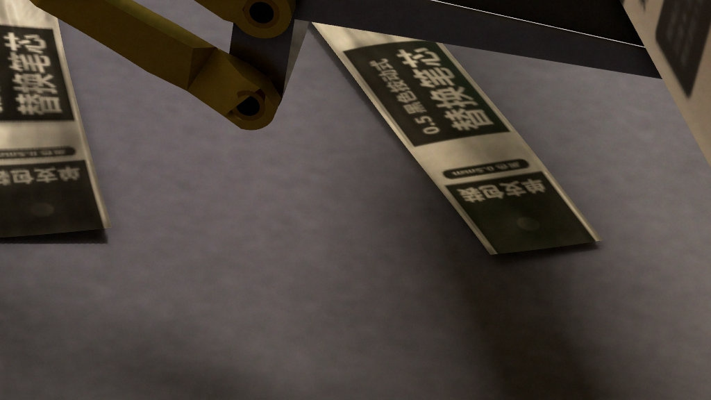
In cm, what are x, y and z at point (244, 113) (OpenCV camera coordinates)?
(-1.8, -1.4, 40.9)

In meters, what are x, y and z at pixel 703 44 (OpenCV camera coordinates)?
(0.050, -0.022, 0.357)

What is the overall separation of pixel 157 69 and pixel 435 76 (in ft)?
0.500

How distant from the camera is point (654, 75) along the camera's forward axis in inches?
15.61

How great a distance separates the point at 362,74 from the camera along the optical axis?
1.800 feet

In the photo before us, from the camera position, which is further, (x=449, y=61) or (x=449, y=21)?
(x=449, y=61)

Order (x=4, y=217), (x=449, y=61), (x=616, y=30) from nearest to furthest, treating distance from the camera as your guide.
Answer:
(x=616, y=30) → (x=4, y=217) → (x=449, y=61)

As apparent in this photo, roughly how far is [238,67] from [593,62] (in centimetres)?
5.8

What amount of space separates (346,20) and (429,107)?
0.461 feet

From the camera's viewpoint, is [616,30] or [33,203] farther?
[33,203]

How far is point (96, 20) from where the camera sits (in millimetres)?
403

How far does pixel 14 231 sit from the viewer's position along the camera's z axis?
483 mm

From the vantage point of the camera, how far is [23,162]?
503 millimetres

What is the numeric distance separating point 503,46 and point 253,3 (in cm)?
4.1

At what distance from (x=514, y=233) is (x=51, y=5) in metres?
0.137

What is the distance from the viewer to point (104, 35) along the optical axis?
0.405 metres

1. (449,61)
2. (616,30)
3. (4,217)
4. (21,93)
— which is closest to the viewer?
(616,30)

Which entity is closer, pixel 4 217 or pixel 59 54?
pixel 4 217

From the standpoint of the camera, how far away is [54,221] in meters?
0.487

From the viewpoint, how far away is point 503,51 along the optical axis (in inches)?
15.70

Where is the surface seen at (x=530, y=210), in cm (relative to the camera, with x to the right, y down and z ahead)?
(3.7, 0.2, 51.4)

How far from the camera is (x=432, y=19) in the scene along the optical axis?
39.8 centimetres

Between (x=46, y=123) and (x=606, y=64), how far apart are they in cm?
15.8
